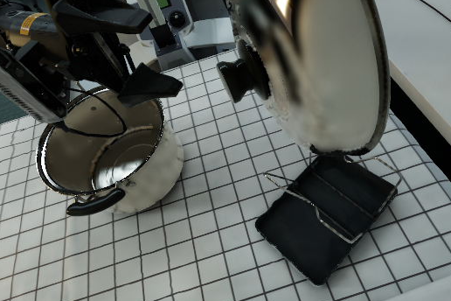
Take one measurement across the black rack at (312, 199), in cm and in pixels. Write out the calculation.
True size ~ 18.9 cm
Edges: (276, 249), (350, 158)
Apparent size = sqrt((350 - 276)**2 + (249 - 158)**2) = 117 px
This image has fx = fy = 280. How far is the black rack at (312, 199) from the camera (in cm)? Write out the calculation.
Depth = focal length * true size / apparent size = 280 * 18.9 / 117 = 45.2 cm
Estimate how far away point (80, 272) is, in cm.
48.7
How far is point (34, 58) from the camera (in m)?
0.279
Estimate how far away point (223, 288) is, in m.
0.442
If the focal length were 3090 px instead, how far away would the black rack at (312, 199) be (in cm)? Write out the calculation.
Depth = focal length * true size / apparent size = 3090 * 18.9 / 117 = 499.2 cm
